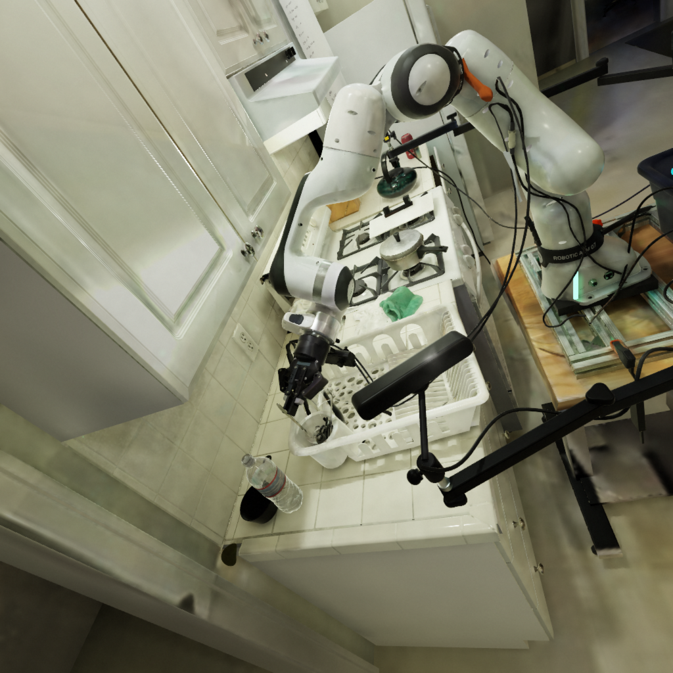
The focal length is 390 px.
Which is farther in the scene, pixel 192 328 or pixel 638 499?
pixel 638 499

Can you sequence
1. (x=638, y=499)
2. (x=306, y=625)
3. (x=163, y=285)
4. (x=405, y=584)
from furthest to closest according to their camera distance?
(x=638, y=499)
(x=306, y=625)
(x=405, y=584)
(x=163, y=285)

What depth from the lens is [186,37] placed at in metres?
0.817

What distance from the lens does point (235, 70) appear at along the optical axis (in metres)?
1.006

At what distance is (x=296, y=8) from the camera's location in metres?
1.671

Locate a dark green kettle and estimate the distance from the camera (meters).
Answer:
(403, 179), 1.851 meters

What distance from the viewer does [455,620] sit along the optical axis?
111.7cm

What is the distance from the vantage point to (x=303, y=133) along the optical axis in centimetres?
172.1

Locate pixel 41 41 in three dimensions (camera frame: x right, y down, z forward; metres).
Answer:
(-0.372, -0.371, 0.492)

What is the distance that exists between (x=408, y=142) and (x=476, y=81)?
2.292 ft

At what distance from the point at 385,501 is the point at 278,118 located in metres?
0.957

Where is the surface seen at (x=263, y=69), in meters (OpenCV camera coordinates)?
(-0.212, -0.772, 1.132)

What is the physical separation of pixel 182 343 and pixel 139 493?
398mm

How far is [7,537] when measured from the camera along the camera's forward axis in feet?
1.943

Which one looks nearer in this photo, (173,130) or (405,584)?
(173,130)

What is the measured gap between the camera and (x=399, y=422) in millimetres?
785

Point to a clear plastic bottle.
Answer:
[280,487]

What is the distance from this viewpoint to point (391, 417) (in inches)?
37.07

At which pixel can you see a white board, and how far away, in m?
[387, 219], 1.732 m

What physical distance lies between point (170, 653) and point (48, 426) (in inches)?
68.55
